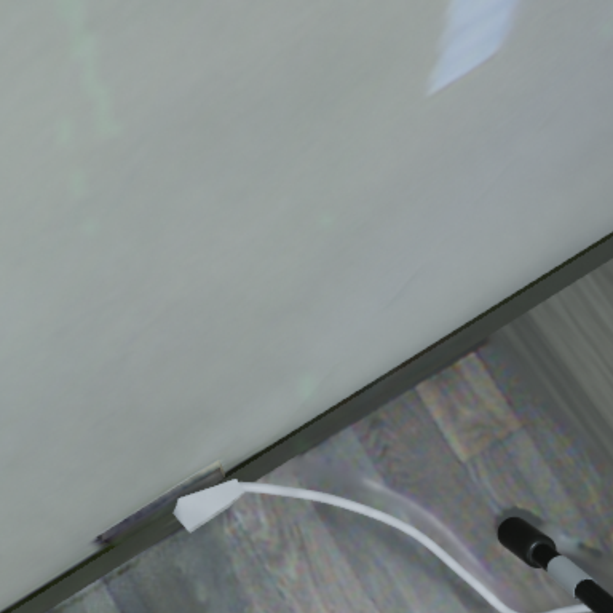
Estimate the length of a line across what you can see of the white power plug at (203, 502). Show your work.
Physical span ≈ 5.6 cm
Endpoints: (178, 519), (237, 480)
Span in the image = √((237 - 178)² + (519 - 480)²) = 71 px
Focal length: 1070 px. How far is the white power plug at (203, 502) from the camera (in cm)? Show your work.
Depth = focal length × physical span / span in the image = 1070 × 5.6 / 71 = 84.4 cm
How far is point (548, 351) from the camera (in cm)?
98.8
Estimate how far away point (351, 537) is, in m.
0.97
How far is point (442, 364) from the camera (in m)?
0.99
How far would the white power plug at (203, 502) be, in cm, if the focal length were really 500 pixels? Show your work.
Depth = focal length × physical span / span in the image = 500 × 5.6 / 71 = 39.4 cm
